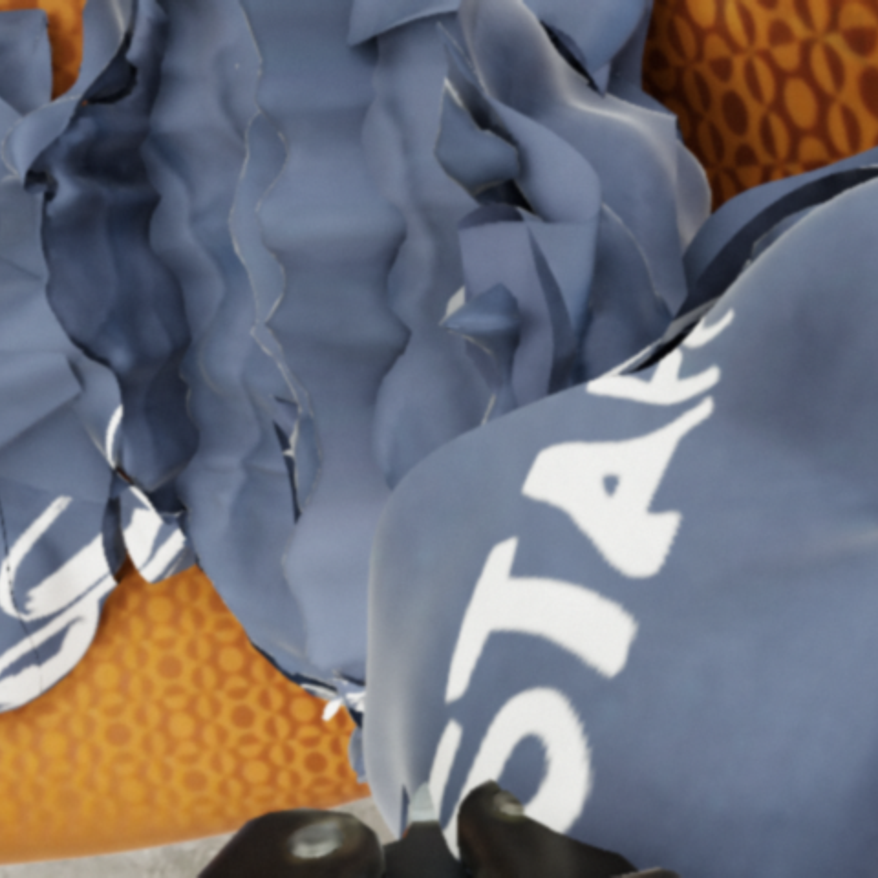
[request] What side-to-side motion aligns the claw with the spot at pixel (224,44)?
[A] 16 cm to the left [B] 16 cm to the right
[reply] A
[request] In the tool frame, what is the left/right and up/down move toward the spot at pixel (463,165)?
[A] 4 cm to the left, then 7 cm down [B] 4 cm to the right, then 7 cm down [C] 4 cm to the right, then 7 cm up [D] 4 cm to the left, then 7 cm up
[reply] D
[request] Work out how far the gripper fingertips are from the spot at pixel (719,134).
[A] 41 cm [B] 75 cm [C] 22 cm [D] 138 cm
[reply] C
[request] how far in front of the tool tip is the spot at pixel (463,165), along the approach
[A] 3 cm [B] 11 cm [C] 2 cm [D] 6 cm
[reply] D
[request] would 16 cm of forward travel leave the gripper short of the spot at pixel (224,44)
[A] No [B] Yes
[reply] B
